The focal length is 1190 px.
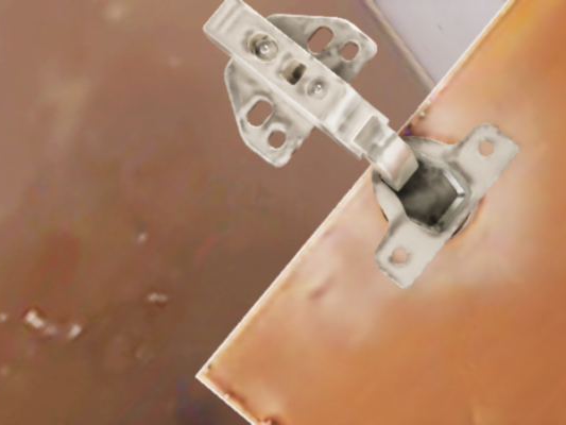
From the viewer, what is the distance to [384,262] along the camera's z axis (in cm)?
41.0

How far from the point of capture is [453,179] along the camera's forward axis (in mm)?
423

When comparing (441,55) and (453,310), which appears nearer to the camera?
(453,310)

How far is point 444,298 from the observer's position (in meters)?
0.411

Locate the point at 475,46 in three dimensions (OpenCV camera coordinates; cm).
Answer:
(6.7, -5.8, 41.7)

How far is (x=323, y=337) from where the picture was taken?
40.9 cm

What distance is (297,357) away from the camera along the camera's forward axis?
40.8cm

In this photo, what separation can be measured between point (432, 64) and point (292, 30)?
2.657 feet

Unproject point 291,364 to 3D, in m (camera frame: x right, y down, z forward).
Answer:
(0.003, 0.052, 0.408)

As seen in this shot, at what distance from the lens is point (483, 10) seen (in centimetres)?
94.1

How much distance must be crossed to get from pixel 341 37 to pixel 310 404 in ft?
0.415

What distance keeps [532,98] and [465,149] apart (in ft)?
0.099

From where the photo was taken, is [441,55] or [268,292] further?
[441,55]

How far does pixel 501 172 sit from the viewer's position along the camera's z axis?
413 millimetres

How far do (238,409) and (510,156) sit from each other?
0.420 feet

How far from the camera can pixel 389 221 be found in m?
0.411

